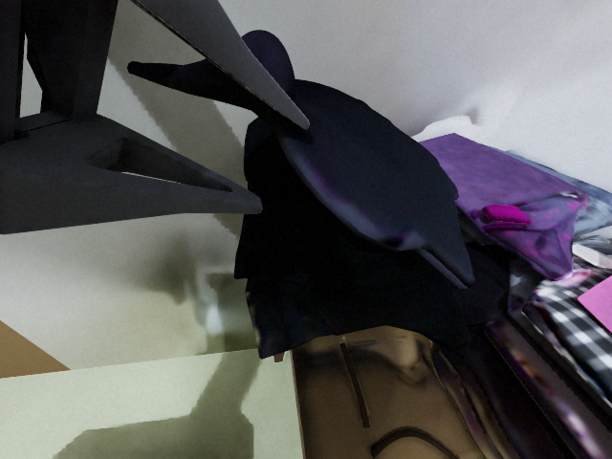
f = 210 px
Question: What's the z-distance of the purple garment at (x=540, y=221) from the camera in cm?
Answer: 27.2

Question: Relative to the camera, is the surface at (x=146, y=207) nearer than the dark cord at (x=375, y=449)?
Answer: yes

Question: Which sits further from the lens, the surface at (x=513, y=71) or the surface at (x=599, y=89)?
Answer: surface at (x=513, y=71)

Question: Is the camera closer to the surface at (x=524, y=288) than to the surface at (x=530, y=299)?
Answer: no

